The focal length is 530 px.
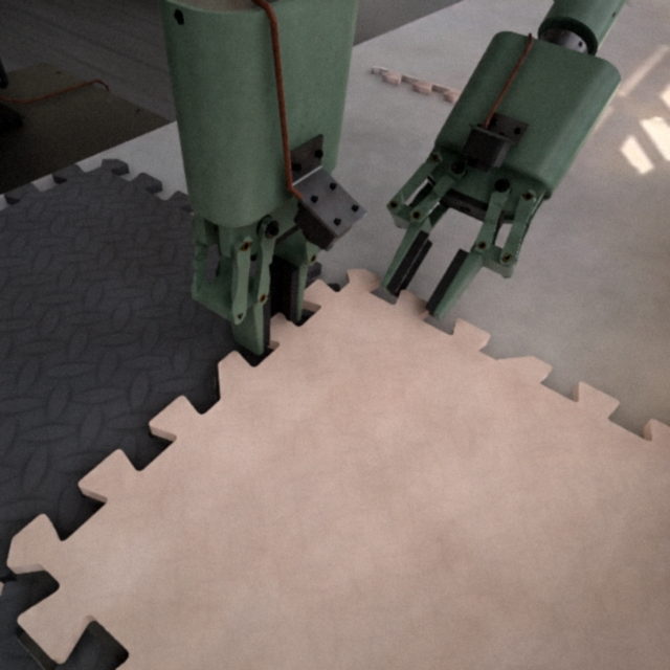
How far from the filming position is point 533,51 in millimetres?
379

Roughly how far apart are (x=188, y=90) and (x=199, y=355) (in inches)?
7.39

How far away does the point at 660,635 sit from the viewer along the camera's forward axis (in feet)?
0.825

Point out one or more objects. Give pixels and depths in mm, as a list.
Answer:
- pink foam edge strip (399, 76): 739 mm

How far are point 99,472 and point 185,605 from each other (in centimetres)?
8.5

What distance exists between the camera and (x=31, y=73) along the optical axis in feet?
3.378

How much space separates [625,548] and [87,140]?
925mm

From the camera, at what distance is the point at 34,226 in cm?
43.6

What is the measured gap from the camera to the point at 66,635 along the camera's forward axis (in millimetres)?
229

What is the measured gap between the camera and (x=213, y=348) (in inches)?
14.35

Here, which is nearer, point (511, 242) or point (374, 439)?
point (374, 439)

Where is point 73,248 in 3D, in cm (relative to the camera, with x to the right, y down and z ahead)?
(-20.8, -6.9, 42.2)

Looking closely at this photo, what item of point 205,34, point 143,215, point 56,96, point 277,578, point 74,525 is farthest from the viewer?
point 56,96

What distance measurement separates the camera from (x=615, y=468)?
0.312 m

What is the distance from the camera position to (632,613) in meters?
0.257

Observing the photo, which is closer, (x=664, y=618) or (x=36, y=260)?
(x=664, y=618)

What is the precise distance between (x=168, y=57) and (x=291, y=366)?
18.9 cm

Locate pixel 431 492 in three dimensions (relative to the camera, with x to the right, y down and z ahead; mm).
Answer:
(53, 86, 291)
